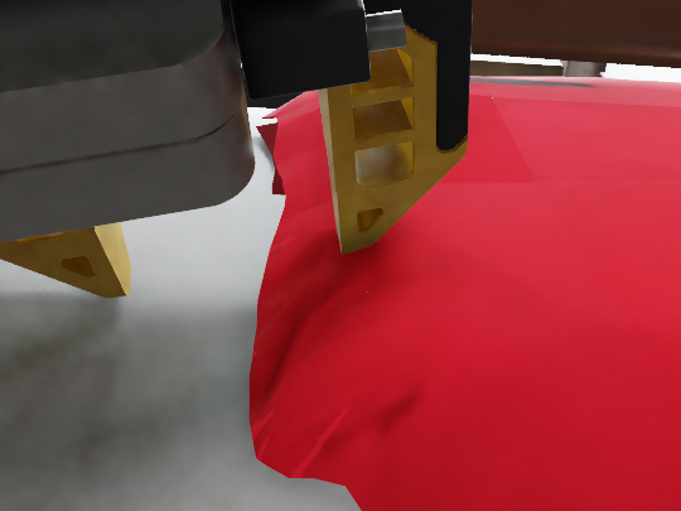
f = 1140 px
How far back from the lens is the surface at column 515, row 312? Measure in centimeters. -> Roughly 19.8cm
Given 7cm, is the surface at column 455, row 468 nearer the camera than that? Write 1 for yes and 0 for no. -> 0
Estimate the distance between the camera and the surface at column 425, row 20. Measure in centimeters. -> Roughly 19.0cm
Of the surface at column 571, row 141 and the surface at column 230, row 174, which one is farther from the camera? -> The surface at column 571, row 141
